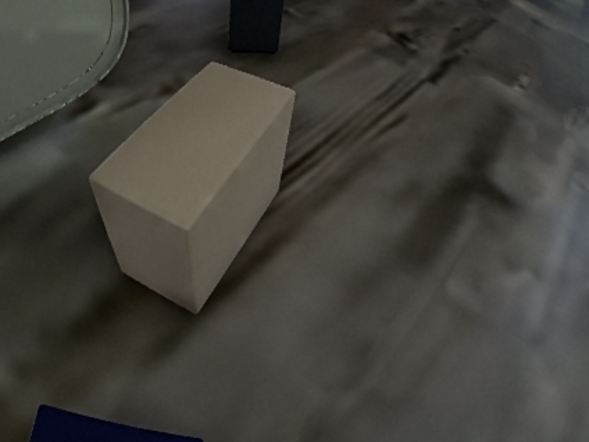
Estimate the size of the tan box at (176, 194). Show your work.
Actual size ≈ 13.8 cm
Endpoints: (125, 273), (254, 76)
Apparent size = √((254 - 125)² + (273 - 76)²) = 235 px
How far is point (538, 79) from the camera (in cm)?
46.1
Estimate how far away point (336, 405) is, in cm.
21.0
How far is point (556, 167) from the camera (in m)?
0.35
